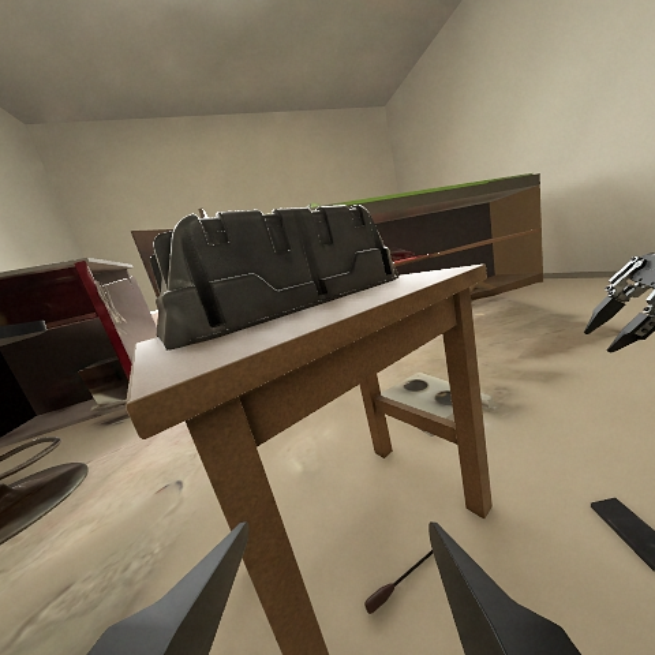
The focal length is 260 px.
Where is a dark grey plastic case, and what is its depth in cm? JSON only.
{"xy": [235, 280], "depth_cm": 28.6}
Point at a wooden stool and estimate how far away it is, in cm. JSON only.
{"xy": [234, 408], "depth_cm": 18.7}
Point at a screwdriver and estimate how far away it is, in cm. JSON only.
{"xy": [382, 591], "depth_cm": 39.5}
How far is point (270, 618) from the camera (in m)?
0.215
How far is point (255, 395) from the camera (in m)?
0.206
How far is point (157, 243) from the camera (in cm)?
27.1
